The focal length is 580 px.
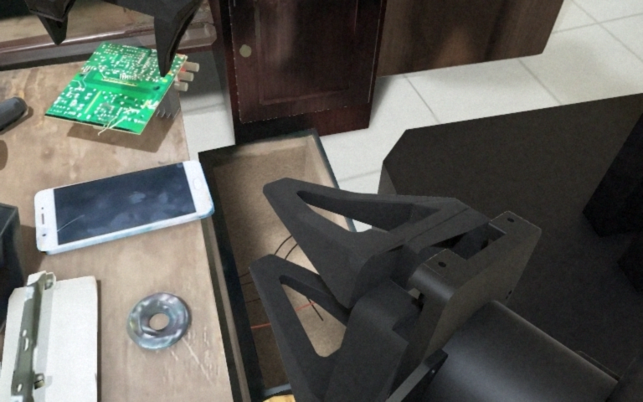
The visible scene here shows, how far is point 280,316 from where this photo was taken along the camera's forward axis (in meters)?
0.243

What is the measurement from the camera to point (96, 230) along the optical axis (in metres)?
0.489

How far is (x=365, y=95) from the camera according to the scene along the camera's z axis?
4.057 feet

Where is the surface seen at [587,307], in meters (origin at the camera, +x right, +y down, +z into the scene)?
(0.355, 0.143, 0.775)

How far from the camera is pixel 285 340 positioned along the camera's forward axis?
234mm

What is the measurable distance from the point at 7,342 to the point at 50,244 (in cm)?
8.9

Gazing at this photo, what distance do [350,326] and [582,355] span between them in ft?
0.280

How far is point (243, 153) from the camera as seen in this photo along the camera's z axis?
3.175ft

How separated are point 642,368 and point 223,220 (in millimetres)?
741

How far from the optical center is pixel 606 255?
83.1 cm

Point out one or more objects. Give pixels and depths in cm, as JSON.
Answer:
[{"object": "dark rounded bar", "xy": [18, 110], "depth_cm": 57.1}, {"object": "green circuit board", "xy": [122, 90], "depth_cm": 55.7}, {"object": "white phone", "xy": [113, 201], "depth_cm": 51.0}]

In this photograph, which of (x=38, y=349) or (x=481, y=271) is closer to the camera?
(x=481, y=271)

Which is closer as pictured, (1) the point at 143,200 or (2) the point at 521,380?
(2) the point at 521,380

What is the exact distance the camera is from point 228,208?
1.052m

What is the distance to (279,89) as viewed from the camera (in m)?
1.159

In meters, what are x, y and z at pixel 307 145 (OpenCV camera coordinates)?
(-0.024, -0.095, 0.996)

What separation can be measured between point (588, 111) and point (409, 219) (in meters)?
0.935

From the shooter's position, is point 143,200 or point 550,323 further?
point 550,323
